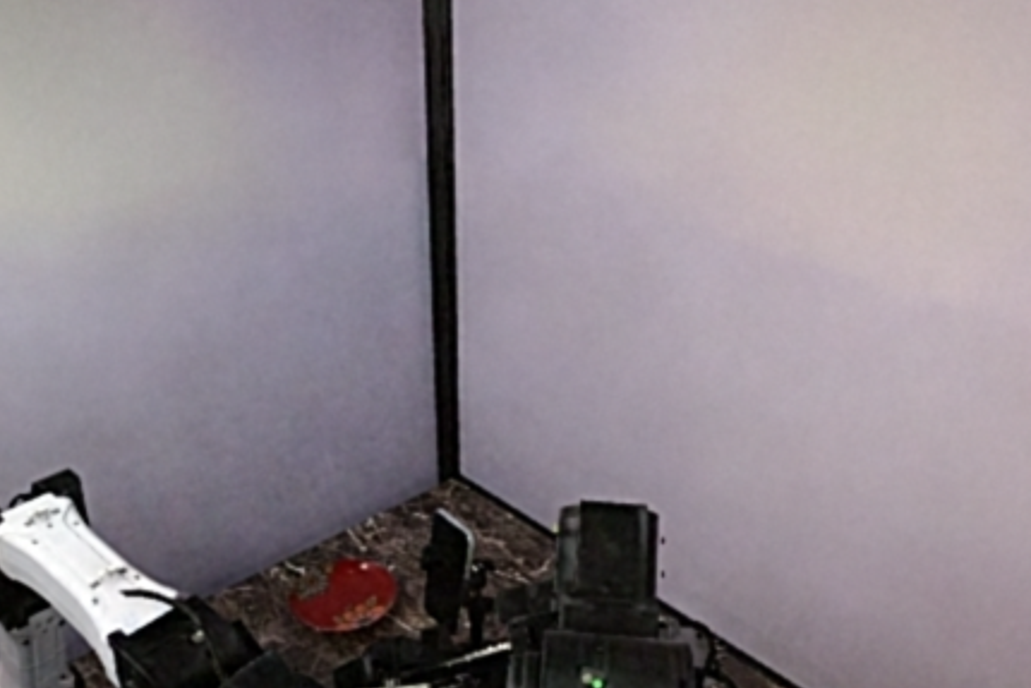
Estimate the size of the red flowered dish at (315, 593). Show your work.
Physical size ≈ 15.5 cm
Edge pixels: (288, 595), (395, 595)
Apparent size = 395 - 288 = 107 px
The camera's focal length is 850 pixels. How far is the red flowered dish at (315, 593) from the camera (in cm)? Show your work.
Depth = focal length * physical size / apparent size = 850 * 15.5 / 107 = 123.1 cm
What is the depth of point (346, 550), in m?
1.36
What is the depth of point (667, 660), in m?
0.37
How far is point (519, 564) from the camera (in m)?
1.33
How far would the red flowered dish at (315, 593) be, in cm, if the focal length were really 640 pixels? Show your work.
Depth = focal length * physical size / apparent size = 640 * 15.5 / 107 = 92.7 cm
